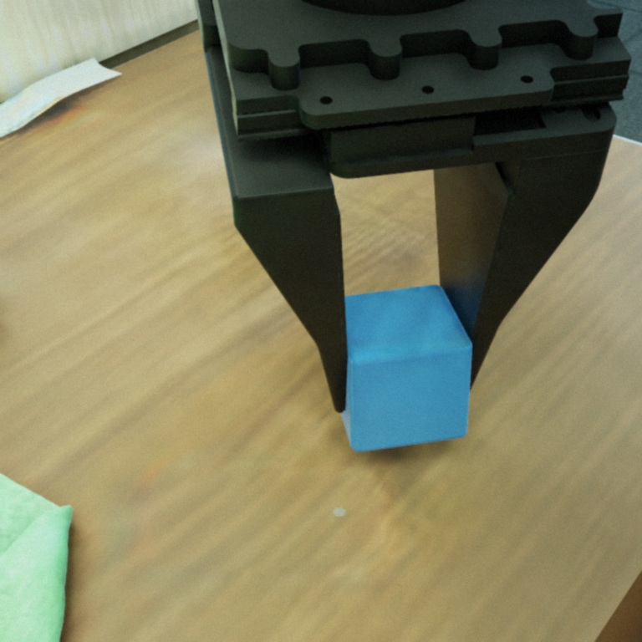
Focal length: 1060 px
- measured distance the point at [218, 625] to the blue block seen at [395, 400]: 6.8cm
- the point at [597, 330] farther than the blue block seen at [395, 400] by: 7.1cm
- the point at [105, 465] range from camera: 28.8cm
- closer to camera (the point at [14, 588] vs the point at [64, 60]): The point at [14, 588]
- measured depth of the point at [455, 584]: 25.4cm
